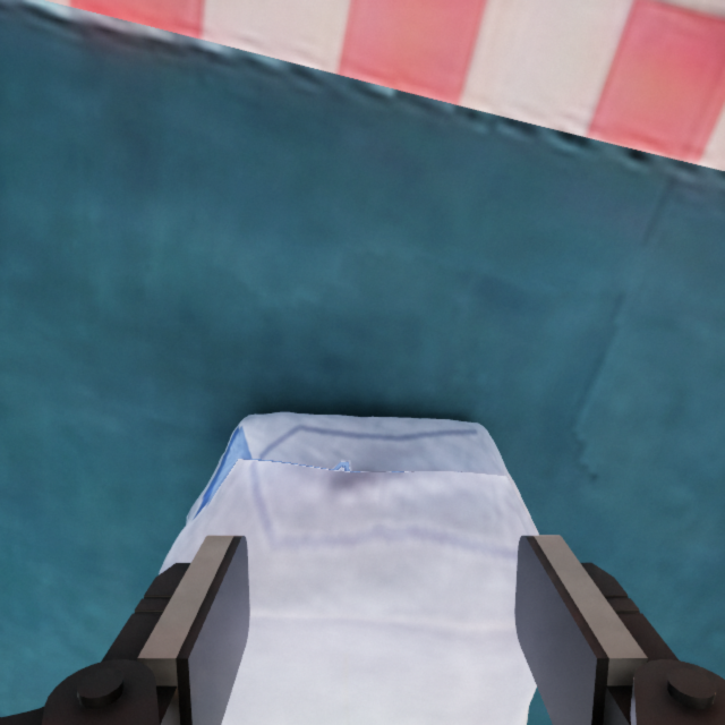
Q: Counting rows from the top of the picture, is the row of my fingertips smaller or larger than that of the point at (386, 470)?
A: larger
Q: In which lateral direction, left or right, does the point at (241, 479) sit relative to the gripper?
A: left
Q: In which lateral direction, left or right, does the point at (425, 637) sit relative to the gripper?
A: right
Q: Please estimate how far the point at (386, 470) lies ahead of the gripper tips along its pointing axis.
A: 71 mm
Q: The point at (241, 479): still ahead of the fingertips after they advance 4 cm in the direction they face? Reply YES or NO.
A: YES
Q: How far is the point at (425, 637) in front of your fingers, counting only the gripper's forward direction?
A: 33 mm
